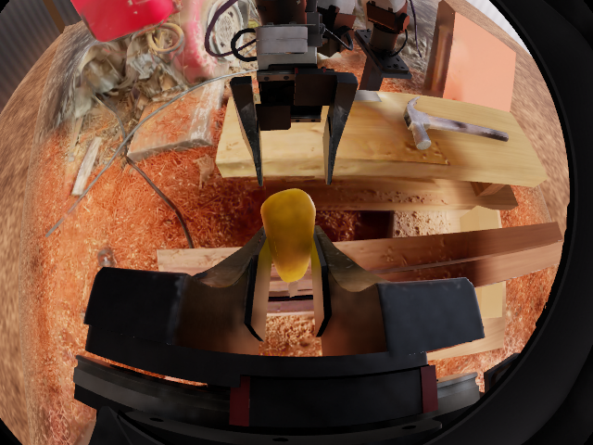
From this vantage point, how far off is the thin curved cable at (184, 223)? Report lengths in cm. Digits only. -> 59.4
What is the distance between the camera and the coiled cord at (169, 50)? Report lengths in cm. Digits only. -> 46.0
Is it the case that the yellow handled chisel at (294, 221) lies farther from the camera than pixel (82, 311)? -> Nope
Please determine how far apart the coiled cord at (169, 50) and the thin curved cable at (184, 223) are. Report lengths in cm. Digits only. -> 45.0
Depth to the wooden block at (185, 121), please. Report lengths in cm. Digits only. -> 64.0
How far into the scene is the small wooden offcut at (88, 160), counting from the camera? Report lengths in cm. Digits only. -> 68.0
